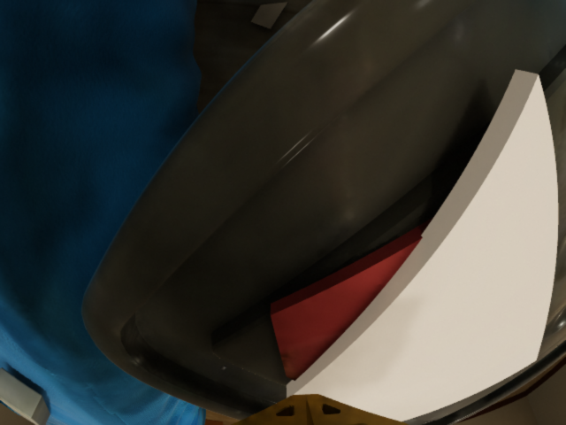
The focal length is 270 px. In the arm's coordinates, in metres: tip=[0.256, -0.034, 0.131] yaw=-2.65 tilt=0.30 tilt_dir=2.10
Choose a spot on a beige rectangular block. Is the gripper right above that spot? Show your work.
Beige rectangular block: at (38, 400)
Where the gripper would land: (300, 331)
Offset right in the image ≈ -0.203 m
Offset up in the image ≈ -0.093 m
Image right, in the arm's axes = (cos(yaw), sin(yaw)) = (cos(-2.65), sin(-2.65)) = (-0.882, -0.472)
Image up, in the arm's axes = (-sin(yaw), cos(yaw)) = (0.472, -0.882)
Move = offset right · image right + offset up · image up = -0.203 · (-0.882, -0.472) + (-0.093) · (0.472, -0.882) = (0.135, 0.178) m
Goal = tip + move = (0.256, -0.034) + (0.135, 0.178) = (0.391, 0.144) m
Distance to move = √(0.135² + 0.178²) = 0.223 m
Lined up (within 0.02 m)? 0.223 ≥ 0.02, so no
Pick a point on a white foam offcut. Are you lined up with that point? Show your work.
White foam offcut: at (448, 318)
Where the gripper would land: (300, 331)
Offset right in the image ≈ 0.062 m
Offset up in the image ≈ 0.010 m
Image right, in the arm's axes = (cos(yaw), sin(yaw)) = (cos(-2.65), sin(-2.65)) = (-0.882, -0.472)
Image up, in the arm's axes = (-sin(yaw), cos(yaw)) = (0.472, -0.882)
Move = offset right · image right + offset up · image up = 0.062 · (-0.882, -0.472) + 0.010 · (0.472, -0.882) = (-0.050, -0.038) m
Goal = tip + move = (0.256, -0.034) + (-0.050, -0.038) = (0.206, -0.072) m
Distance to move = √((-0.050)² + (-0.038)²) = 0.063 m
Lined up (within 0.02 m)? 0.063 ≥ 0.02, so no
